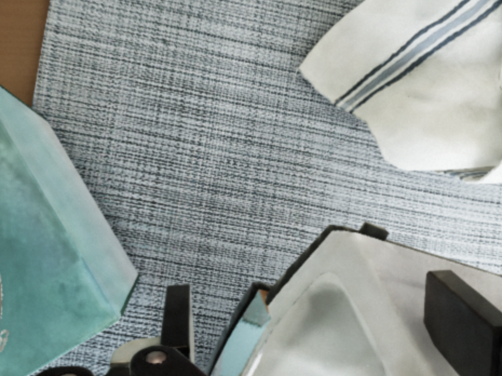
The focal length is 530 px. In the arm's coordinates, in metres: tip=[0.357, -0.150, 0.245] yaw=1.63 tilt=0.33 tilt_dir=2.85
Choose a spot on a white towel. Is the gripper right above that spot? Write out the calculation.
White towel: at (484, 11)
Where the gripper would land: (227, 259)
Gap right in the image ≈ 0.147 m
Gap up in the image ≈ 0.134 m
Image right, in the arm's axes = (cos(yaw), sin(yaw)) = (cos(1.63), sin(1.63)) = (-0.059, 0.998)
Image up, in the arm's axes = (-sin(yaw), cos(yaw)) = (-0.998, -0.059)
Move = gap right × image right + gap up × image up = 0.147 × (-0.059, 0.998) + 0.134 × (-0.998, -0.059) = (-0.142, 0.139) m
New position = tip + move = (0.357, -0.150) + (-0.142, 0.139) = (0.215, -0.011) m
Distance to move = √((-0.142)² + 0.139²) = 0.199 m
Lined up (within 0.02 m)? 0.199 ≥ 0.02, so no
